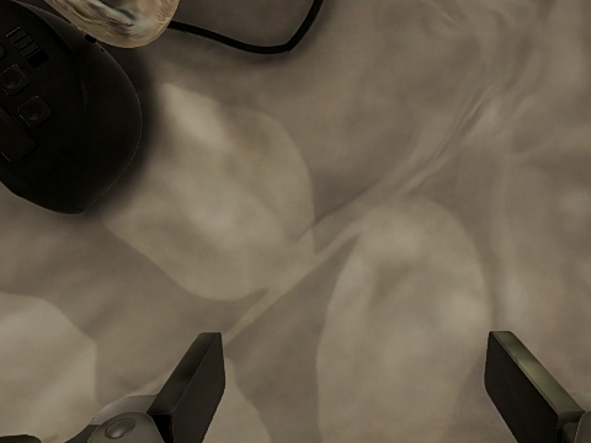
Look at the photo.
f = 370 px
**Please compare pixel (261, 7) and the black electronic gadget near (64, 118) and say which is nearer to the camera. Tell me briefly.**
That would be the black electronic gadget near (64, 118).

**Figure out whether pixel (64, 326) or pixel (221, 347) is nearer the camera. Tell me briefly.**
Looks like pixel (221, 347).

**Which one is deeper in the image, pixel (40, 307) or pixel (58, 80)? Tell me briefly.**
I'd go with pixel (40, 307).

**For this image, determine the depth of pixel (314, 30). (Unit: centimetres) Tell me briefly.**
The depth is 18.5 cm.

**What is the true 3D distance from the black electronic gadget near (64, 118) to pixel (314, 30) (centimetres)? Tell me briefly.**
Straight line: 12.0 cm.

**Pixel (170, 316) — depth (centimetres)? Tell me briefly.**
Depth: 18.3 cm.

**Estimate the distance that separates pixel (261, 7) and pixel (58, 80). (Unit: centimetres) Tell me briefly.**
Around 10.0 cm, point to point.

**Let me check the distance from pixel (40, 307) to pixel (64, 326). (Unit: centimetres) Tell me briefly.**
Roughly 2.1 cm.

